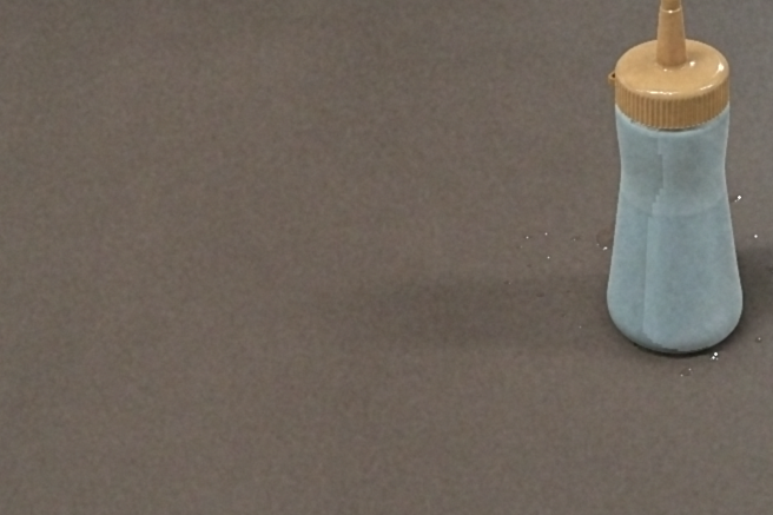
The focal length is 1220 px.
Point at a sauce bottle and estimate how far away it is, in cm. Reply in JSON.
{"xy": [658, 295], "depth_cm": 61.7}
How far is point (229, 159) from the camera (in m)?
0.84
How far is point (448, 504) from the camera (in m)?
0.58
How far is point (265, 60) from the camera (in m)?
0.95
